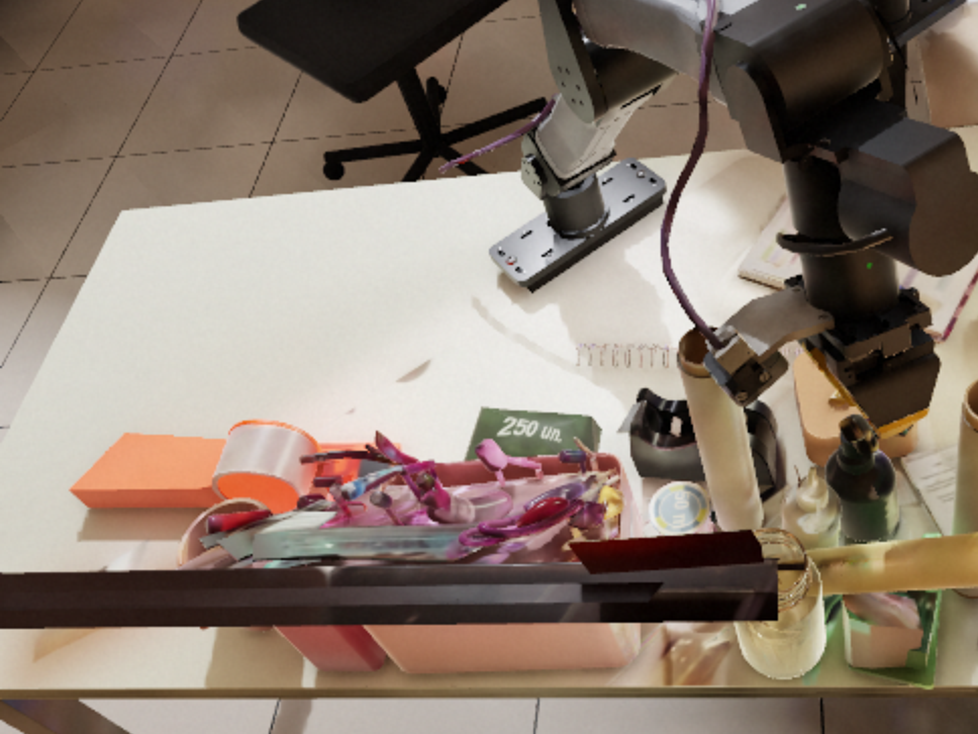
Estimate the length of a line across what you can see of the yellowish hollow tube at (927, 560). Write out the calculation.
True span ≈ 3.4 cm
Edges: (925, 538), (930, 590)
Apparent span = √((930 − 925)² + (590 − 538)²) = 52 px
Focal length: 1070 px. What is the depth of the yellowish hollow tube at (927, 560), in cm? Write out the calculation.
Depth = focal length × true span / apparent span = 1070 × 3.4 / 52 = 70.0 cm
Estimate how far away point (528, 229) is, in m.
1.153
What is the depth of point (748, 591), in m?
0.645
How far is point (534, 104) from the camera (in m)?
2.416
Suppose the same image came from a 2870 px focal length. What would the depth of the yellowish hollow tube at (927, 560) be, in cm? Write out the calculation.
Depth = focal length × true span / apparent span = 2870 × 3.4 / 52 = 187.7 cm
